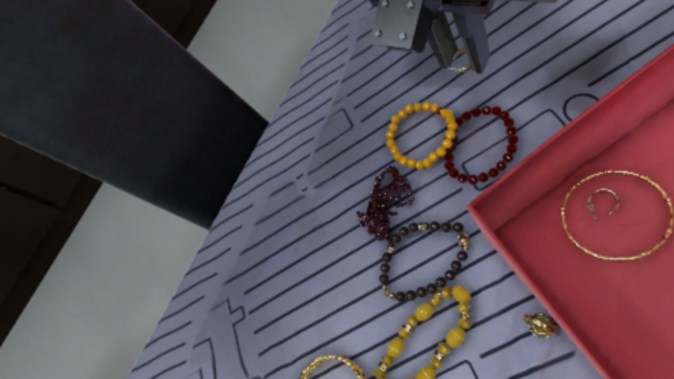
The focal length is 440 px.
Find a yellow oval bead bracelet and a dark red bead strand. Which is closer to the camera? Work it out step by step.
Yellow oval bead bracelet: pixel (457, 334), depth ≈ 29.0 cm
Dark red bead strand: pixel (383, 227), depth ≈ 34.4 cm
Depths: 29.0 < 34.4
Answer: yellow oval bead bracelet
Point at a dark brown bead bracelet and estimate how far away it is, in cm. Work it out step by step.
Pixel: (462, 237)
Edges: (424, 221), (424, 296)
Apparent span = 296 - 221 = 75 px
True span ≈ 5.4 cm
Depth = focal length × true span / apparent span = 440 × 5.4 / 75 = 31.7 cm
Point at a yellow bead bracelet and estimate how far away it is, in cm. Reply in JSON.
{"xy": [449, 121], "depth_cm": 35.4}
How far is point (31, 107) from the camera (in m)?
0.36
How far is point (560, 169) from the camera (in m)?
0.30
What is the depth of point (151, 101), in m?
0.44
